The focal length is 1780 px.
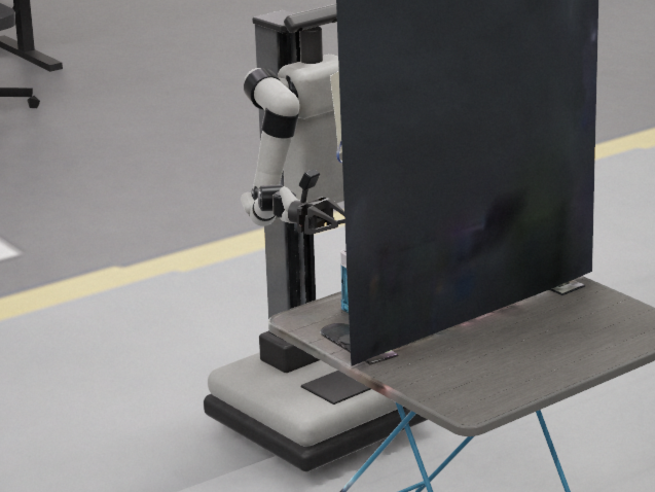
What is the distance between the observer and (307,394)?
5006 millimetres

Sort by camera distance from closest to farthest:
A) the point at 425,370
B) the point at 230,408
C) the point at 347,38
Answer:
the point at 347,38 → the point at 425,370 → the point at 230,408

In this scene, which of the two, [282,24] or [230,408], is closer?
[282,24]

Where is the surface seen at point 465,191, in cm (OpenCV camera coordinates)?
(31.3, -12.3, 405.1)

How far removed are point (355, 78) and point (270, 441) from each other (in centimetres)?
153.8

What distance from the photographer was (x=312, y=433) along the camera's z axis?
4870 mm

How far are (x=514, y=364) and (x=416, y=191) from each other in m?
0.442

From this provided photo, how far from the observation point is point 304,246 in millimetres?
5059

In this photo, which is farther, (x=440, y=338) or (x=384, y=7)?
(x=440, y=338)

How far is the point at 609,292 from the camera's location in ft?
14.143

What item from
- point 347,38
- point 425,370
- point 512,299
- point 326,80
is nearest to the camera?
point 347,38

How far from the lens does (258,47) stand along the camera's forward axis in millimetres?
4855

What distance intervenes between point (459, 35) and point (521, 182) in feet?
1.433

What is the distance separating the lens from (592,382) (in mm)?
3893

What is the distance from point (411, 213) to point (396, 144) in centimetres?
17.7

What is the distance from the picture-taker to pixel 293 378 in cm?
510.4

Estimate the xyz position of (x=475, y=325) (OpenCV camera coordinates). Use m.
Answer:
(0.346, 0.186, 4.160)

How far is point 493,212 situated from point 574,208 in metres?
0.278

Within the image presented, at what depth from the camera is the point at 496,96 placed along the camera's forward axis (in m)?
4.025

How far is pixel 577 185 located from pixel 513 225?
8.66 inches

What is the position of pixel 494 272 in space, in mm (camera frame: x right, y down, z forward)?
(391, 62, 4184)

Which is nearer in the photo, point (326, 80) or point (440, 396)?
point (440, 396)

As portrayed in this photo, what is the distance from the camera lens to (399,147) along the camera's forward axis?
12.745 ft
